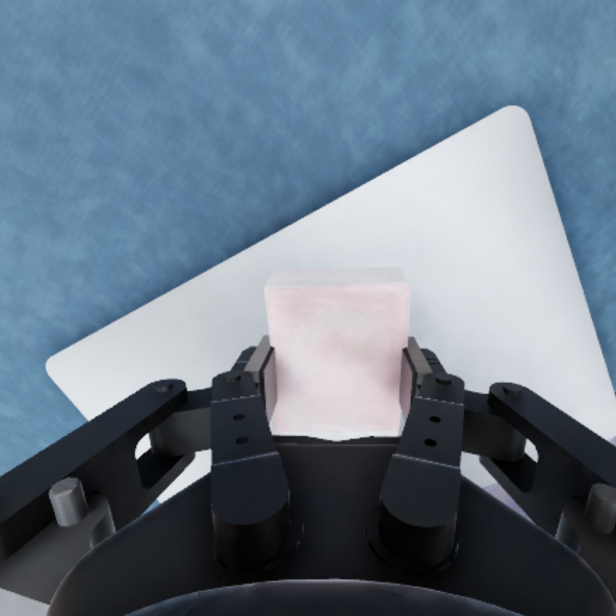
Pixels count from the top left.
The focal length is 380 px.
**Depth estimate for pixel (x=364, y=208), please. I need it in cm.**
Roughly 19.9 cm from the viewpoint.

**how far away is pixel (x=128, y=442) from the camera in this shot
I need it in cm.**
I'd say 9.1 cm.

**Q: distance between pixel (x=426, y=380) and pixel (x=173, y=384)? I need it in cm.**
Around 7.4 cm.

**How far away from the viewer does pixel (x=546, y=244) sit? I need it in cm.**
I'd say 19.5 cm.

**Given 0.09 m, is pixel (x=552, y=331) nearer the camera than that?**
Nope.

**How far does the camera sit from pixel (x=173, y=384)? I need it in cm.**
11.3 cm, roughly.

